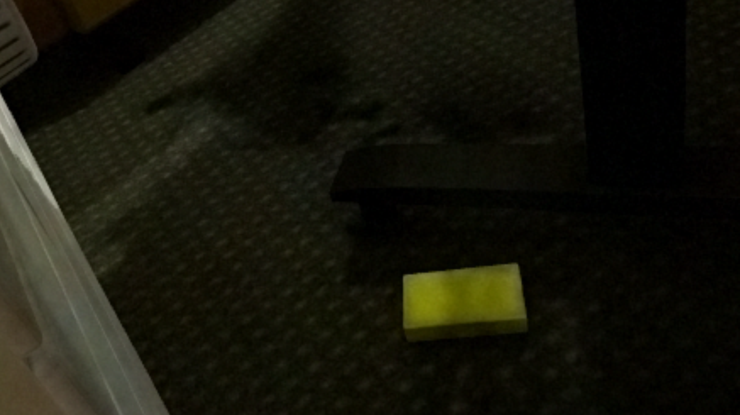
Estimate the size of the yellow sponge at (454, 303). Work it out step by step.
Real size ≈ 11.3 cm
Opposite edges: (403, 309), (522, 297)
Apparent size = √((522 − 403)² + (309 − 297)²) = 120 px
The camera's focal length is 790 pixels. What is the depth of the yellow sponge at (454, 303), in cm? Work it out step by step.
Depth = focal length × real size / apparent size = 790 × 11.3 / 120 = 74.4 cm
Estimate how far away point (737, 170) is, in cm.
70.8
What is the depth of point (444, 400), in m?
0.707
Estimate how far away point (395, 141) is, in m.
1.002
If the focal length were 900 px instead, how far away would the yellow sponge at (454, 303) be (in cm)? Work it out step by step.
Depth = focal length × real size / apparent size = 900 × 11.3 / 120 = 84.8 cm
